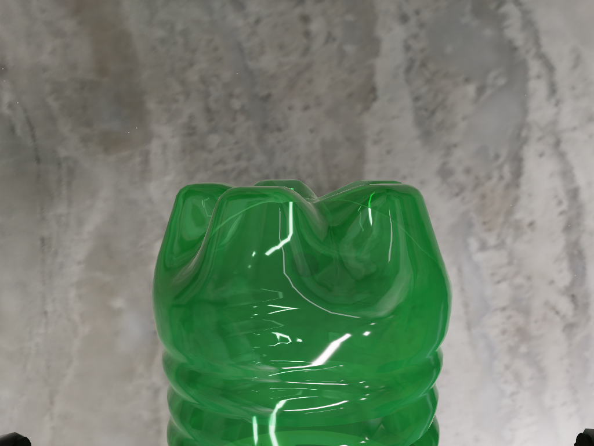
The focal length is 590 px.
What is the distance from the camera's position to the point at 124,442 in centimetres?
17.1

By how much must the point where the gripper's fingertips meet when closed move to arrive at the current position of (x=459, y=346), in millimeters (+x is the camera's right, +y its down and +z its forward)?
(45, -5, 65)

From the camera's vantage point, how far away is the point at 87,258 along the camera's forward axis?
6.55 inches

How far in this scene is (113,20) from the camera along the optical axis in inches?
6.31

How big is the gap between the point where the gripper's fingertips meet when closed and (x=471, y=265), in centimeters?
8.3

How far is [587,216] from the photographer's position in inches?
6.32

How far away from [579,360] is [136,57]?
14.8 centimetres

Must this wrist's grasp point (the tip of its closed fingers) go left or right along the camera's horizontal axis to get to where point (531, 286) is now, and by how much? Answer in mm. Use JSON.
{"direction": "right", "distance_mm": 64}

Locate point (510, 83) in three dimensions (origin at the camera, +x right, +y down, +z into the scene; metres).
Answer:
(0.057, -0.037, 0.158)

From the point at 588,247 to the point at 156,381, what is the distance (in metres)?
0.126

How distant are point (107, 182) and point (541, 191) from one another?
0.392ft

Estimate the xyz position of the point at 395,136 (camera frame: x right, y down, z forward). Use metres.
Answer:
(0.027, -0.023, 0.160)

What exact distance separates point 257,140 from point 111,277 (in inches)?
2.22

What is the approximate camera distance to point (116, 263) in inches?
6.55

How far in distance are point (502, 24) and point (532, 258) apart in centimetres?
6.3

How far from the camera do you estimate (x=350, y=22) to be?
0.158 metres

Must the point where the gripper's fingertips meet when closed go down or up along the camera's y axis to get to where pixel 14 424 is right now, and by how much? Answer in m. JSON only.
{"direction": "down", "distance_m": 0.019}

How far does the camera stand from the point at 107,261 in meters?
0.166

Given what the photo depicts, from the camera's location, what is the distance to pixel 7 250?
167 mm

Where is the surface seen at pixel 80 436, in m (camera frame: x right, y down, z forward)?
(-0.063, 0.062, 0.171)

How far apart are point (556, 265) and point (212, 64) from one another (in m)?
0.109

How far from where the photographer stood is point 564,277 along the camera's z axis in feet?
0.532
